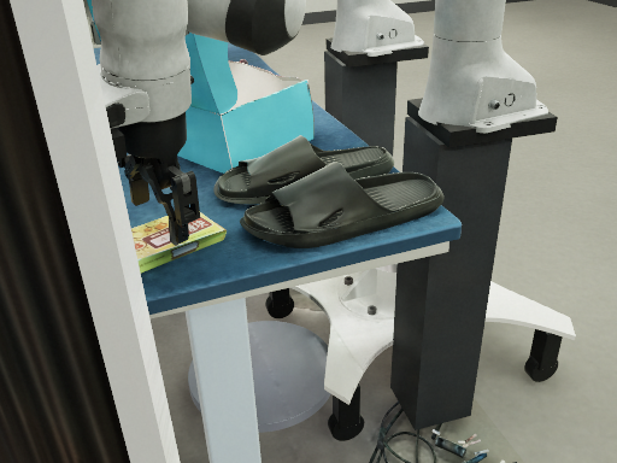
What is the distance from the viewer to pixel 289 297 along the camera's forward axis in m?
1.772

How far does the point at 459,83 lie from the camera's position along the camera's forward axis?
1.022 m

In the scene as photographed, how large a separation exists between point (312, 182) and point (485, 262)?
1.784ft

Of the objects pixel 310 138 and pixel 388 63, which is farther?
pixel 388 63

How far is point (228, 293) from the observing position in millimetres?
731

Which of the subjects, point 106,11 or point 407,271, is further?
point 407,271

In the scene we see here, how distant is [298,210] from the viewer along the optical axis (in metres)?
0.778

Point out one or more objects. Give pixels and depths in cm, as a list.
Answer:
- dark slide sandal [310, 217]: 77.4 cm

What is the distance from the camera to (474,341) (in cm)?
131.1

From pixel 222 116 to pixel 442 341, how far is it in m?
0.678

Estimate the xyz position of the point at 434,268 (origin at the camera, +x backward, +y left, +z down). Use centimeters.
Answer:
(-117.8, -23.8, 6.9)

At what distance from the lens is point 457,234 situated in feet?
2.696

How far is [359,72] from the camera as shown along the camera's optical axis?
1481 mm

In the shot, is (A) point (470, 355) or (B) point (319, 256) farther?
(A) point (470, 355)

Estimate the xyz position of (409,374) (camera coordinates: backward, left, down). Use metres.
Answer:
(-1.373, -0.222, 0.315)

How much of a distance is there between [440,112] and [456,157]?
81 mm

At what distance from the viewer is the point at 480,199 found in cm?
112.8

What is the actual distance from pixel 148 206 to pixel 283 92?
28.1 centimetres
